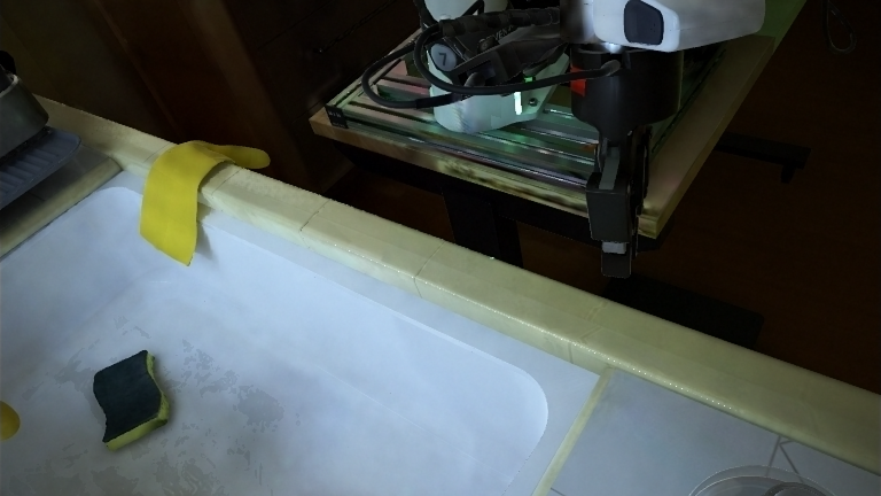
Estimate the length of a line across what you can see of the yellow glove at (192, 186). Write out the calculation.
Real size ≈ 15.9 cm
Opposite edges: (149, 242), (225, 145)
Size in pixels = sqrt((225 - 149)^2 + (242 - 145)^2) = 123 px
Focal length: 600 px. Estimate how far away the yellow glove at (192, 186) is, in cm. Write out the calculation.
Depth = focal length * real size / size in pixels = 600 * 15.9 / 123 = 77.6 cm
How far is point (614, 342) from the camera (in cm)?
45.9
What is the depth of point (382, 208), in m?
2.101
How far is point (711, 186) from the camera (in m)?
1.855
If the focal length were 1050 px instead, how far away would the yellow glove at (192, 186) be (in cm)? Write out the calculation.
Depth = focal length * real size / size in pixels = 1050 * 15.9 / 123 = 135.7 cm
